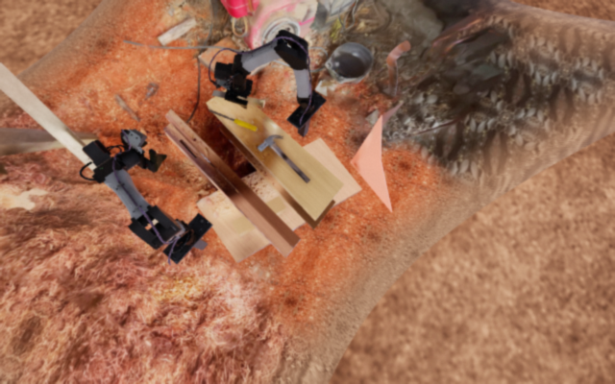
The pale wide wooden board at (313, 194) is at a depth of 1.42 meters.
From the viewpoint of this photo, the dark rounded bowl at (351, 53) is 1.89 meters away.
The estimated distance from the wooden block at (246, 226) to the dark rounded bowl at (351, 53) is 1.22 meters.
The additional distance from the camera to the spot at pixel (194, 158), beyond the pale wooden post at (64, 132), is 0.38 meters.
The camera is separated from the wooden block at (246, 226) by 1.46 meters.
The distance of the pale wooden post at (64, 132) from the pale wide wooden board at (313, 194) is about 0.95 meters.
